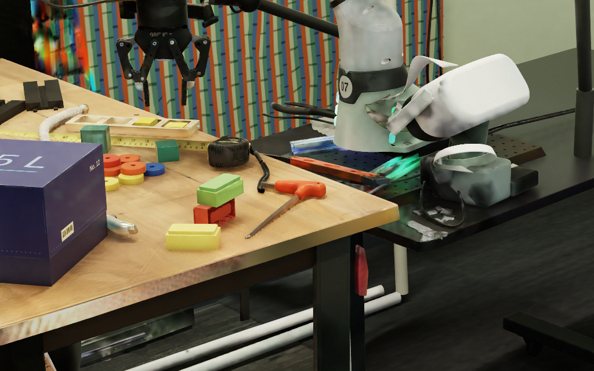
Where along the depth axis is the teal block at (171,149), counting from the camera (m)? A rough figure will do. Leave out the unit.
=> 2.0
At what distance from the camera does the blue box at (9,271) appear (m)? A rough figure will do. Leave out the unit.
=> 1.6
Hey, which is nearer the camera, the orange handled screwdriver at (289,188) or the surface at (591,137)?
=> orange handled screwdriver at (289,188)
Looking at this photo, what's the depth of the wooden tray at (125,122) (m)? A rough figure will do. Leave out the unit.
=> 2.2
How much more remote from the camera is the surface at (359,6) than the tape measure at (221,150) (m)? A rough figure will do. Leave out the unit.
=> 0.3
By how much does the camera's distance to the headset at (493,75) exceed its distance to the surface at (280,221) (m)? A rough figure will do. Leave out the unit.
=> 0.4
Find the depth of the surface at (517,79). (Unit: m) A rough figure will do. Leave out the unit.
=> 2.2
